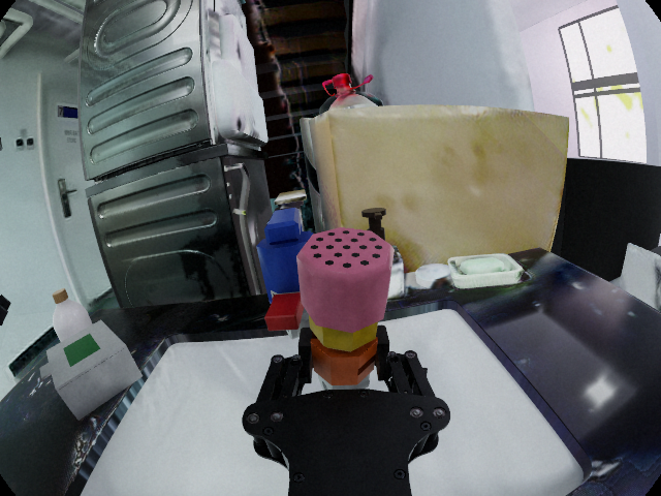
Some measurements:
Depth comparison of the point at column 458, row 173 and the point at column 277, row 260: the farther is the point at column 458, row 173.
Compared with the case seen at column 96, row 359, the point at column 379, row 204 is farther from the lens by 21.8 cm.
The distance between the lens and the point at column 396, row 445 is 8.6 cm.
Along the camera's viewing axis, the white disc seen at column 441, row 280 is 39.4 cm out.
